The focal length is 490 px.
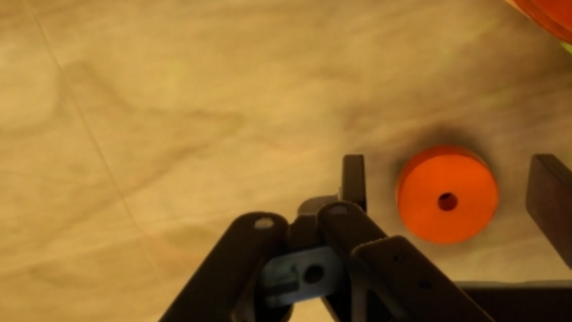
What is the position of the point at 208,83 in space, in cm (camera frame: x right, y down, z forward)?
(-2.7, -2.7, 17.5)

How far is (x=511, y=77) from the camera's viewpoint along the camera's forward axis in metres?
0.161

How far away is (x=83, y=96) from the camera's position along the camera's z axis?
7.19 inches

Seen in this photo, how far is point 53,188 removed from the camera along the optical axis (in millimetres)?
198

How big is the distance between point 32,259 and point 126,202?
0.160ft

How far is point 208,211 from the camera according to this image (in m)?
0.195

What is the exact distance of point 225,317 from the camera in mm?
89

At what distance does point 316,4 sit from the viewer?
0.525 ft

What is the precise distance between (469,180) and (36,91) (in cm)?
15.7

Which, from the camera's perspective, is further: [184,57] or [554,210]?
[184,57]

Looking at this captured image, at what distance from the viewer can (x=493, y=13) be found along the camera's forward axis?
0.154 meters

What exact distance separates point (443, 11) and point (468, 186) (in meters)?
0.062

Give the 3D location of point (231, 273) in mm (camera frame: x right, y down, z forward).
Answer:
(-10, 23, 101)

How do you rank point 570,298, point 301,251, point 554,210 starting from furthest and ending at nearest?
point 554,210 → point 301,251 → point 570,298

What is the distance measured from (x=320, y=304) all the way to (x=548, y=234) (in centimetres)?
9.9

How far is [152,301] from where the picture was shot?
214mm
